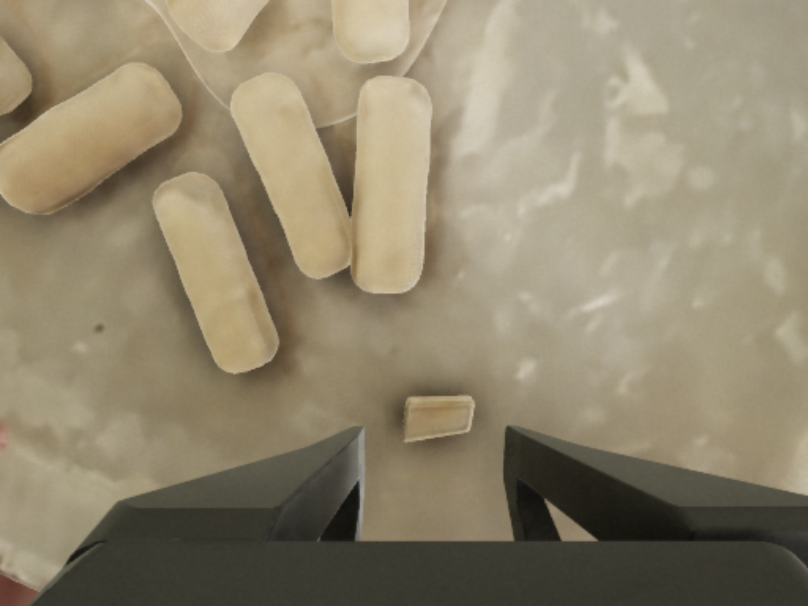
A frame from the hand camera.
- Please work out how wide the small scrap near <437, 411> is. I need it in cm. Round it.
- My estimate is 1cm.
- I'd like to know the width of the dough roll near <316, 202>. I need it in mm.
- It measures about 19mm.
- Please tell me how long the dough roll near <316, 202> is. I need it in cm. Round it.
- 6cm or so.
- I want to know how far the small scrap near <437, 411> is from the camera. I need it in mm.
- Around 150mm.
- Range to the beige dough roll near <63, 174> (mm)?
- That's 142mm.
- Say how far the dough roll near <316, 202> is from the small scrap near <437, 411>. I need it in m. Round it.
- It's about 0.07m.
